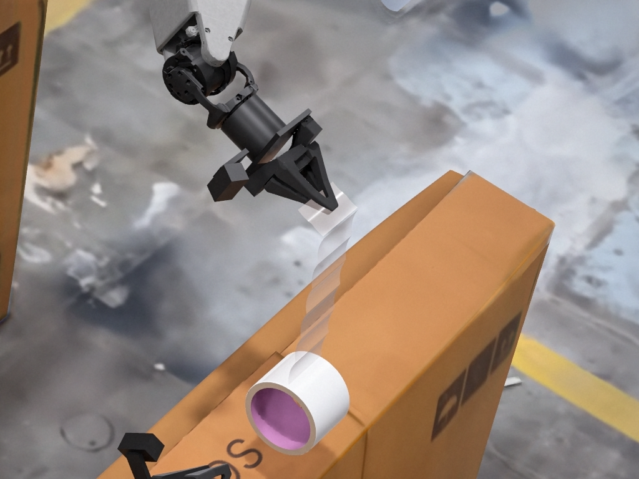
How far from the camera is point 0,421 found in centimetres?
387.5

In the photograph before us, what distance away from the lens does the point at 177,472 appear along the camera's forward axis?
2.667 meters

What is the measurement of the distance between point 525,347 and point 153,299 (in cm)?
68.5

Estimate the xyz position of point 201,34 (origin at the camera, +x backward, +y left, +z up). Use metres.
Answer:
(-2.619, 0.132, 0.230)

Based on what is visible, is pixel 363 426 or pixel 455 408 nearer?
pixel 363 426

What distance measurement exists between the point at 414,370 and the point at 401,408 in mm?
52

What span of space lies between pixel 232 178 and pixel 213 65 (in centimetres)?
14.4

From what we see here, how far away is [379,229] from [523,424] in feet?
3.091

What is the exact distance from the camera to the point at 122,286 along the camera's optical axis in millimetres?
4185

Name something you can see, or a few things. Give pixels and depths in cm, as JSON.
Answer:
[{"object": "tape", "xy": [322, 309], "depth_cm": 271.9}]

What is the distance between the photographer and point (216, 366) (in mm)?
4076

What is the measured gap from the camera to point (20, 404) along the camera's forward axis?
3913 millimetres

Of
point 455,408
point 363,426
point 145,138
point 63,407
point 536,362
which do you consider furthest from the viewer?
point 145,138

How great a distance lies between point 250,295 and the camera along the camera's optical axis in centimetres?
423.5

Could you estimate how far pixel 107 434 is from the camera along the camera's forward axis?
3900 mm

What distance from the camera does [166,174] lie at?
4451 millimetres

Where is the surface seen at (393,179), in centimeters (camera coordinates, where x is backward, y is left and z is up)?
(-457.4, -14.5, 11.7)

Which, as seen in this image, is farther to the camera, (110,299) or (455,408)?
(110,299)
